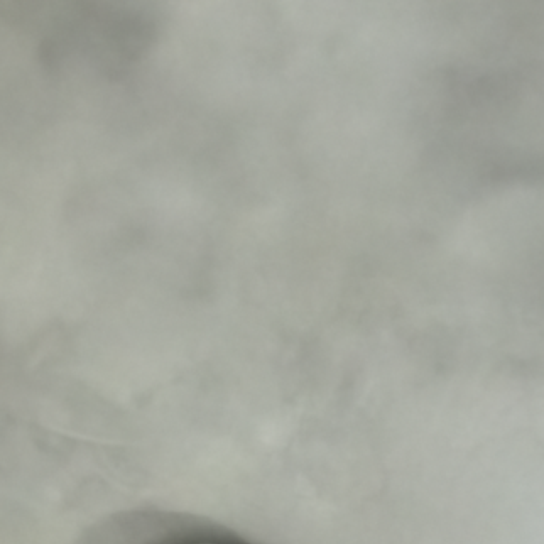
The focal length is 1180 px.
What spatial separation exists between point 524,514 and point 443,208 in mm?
118

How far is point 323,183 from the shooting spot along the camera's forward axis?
44.4 cm

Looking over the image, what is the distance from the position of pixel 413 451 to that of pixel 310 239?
0.089m

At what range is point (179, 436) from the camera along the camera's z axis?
0.450m

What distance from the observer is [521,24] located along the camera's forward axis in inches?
17.24

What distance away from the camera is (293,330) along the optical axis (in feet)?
1.464

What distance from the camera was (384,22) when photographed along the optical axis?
44.1cm

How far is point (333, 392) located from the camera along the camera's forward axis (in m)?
0.446

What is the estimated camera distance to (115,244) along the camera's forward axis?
1.477 feet

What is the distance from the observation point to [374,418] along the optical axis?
1.460 feet

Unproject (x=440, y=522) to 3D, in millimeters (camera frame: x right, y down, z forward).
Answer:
(63, 94, 444)

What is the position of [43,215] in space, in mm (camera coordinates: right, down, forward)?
(-88, -22, 452)

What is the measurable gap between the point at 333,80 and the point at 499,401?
0.437 feet

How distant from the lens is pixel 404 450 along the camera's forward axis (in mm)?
444

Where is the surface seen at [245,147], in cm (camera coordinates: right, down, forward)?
(-1.0, -4.6, 44.6)

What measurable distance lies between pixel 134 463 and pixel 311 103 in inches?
5.98

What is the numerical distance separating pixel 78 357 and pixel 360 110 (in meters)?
0.141

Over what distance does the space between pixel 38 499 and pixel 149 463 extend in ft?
0.154
